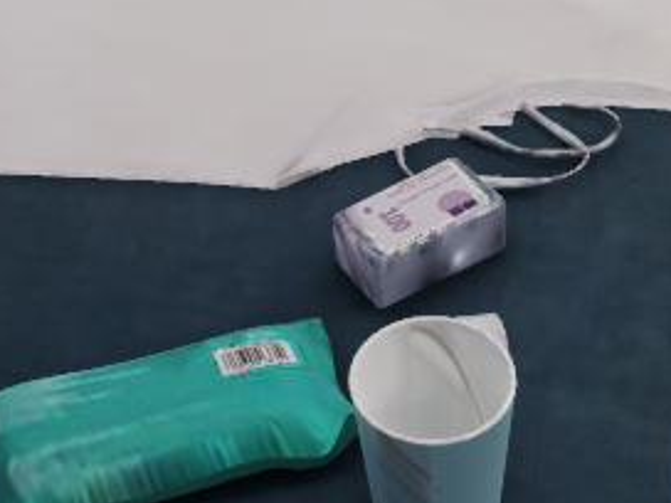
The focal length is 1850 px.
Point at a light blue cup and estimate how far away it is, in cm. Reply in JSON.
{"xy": [455, 368], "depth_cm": 90.6}
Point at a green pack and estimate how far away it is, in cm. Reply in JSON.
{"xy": [228, 400], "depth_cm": 94.8}
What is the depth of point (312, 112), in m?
1.155
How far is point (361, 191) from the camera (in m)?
1.103
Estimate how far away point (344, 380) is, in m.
0.999
